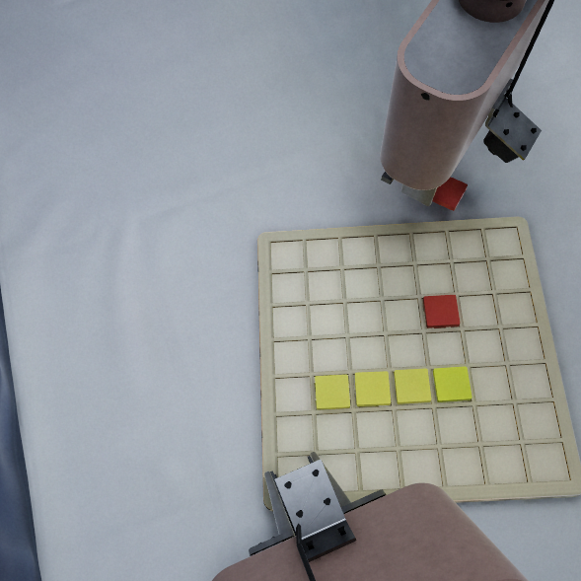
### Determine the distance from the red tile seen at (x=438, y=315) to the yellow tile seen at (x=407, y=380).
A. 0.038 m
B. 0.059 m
B

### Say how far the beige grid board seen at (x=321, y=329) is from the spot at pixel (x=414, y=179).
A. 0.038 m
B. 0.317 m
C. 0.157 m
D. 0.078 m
C

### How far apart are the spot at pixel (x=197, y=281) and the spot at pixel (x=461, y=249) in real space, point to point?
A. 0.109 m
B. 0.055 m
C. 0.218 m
C

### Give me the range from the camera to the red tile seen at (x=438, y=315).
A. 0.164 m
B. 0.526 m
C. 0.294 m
B

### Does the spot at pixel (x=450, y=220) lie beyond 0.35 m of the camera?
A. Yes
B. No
A

